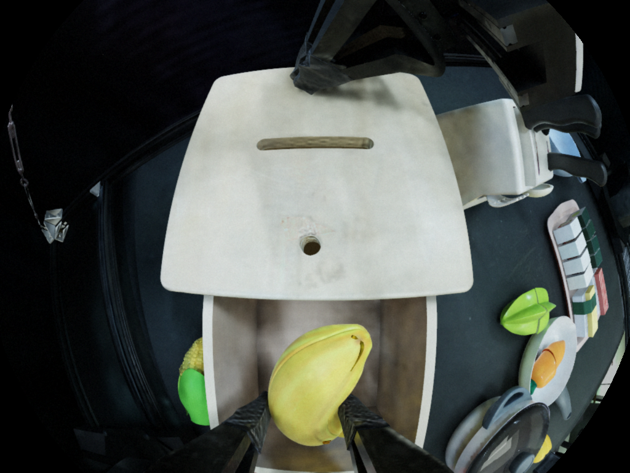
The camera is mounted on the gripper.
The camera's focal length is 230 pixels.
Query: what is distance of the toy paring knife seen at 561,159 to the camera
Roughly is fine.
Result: 9 cm.
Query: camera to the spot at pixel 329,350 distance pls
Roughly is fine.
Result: 7 cm.
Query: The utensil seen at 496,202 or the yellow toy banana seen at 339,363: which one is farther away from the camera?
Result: The utensil.
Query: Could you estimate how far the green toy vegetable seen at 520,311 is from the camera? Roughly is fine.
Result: 15 cm.
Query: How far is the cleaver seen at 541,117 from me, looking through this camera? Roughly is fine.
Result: 7 cm.
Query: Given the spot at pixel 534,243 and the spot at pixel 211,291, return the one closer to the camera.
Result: The spot at pixel 211,291.
